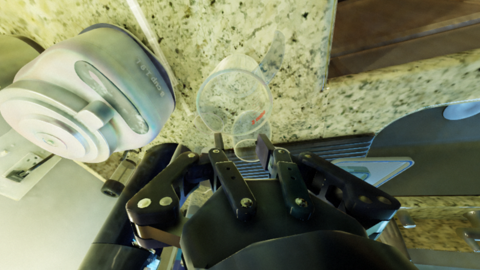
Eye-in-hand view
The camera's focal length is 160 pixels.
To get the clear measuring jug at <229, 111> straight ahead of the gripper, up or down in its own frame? It's down in the gripper's frame.
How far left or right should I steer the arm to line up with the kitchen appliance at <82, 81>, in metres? About 0.216 m left.
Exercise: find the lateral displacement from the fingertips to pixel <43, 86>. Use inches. 10.8 in left, more or less.
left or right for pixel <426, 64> It's right for pixel <426, 64>.
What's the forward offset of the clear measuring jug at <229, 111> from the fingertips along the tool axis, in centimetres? About 16.5 cm.
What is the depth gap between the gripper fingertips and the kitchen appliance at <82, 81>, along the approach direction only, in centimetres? Something like 11.5 cm.
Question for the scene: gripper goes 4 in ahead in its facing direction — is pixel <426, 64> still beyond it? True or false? true
